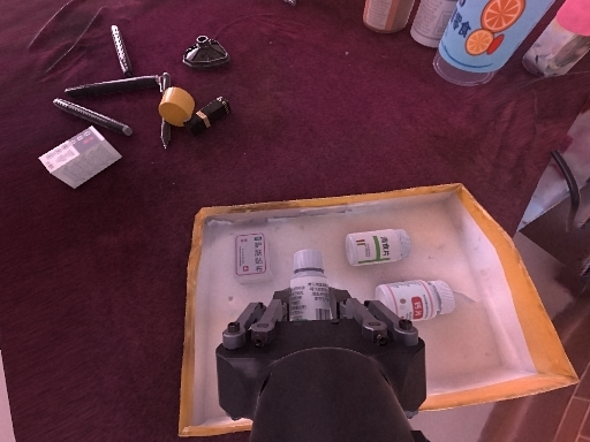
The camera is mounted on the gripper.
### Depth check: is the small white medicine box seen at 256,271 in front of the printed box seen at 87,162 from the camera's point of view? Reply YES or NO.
YES

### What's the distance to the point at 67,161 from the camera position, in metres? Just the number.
0.299

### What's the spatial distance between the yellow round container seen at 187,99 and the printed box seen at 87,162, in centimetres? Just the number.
15.3

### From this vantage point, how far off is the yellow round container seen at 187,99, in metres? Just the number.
0.346

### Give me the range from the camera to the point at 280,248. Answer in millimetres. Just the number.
279

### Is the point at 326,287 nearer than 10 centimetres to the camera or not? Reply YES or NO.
NO

